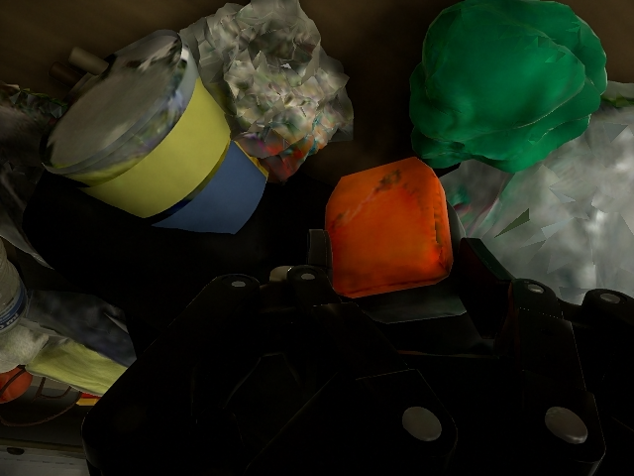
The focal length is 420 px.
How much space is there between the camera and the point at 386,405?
0.225 ft

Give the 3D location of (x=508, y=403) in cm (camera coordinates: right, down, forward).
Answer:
(3.8, 3.3, 8.4)

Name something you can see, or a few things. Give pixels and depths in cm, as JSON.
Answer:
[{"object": "dark brown cylinder", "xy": [70, 79], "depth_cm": 18.8}, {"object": "crumpled wrapper", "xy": [264, 108], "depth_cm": 16.4}]

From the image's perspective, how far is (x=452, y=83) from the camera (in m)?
0.14

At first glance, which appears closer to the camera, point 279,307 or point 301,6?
point 279,307

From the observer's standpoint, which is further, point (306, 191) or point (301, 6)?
point (306, 191)

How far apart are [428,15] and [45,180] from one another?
161 millimetres

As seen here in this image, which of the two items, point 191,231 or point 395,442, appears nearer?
point 395,442

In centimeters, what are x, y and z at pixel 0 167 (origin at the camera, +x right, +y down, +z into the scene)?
(-15.1, -3.4, 19.9)

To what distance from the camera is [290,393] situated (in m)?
0.19

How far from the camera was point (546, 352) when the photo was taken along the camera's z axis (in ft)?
0.28

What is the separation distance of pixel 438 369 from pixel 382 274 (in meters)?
0.06

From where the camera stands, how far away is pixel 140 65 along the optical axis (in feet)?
0.55

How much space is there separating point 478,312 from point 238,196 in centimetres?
10.4

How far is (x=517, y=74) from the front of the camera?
0.14 metres

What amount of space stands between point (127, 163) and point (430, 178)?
11.4cm

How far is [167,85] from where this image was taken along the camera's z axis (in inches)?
5.63

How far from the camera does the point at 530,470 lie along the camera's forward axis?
0.07m
